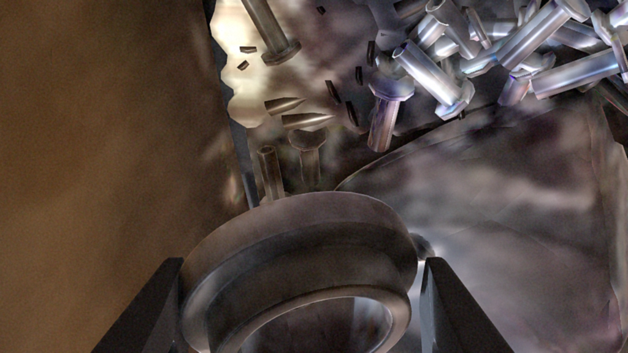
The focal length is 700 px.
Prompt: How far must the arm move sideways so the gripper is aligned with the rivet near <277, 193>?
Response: 1.0cm to the left.

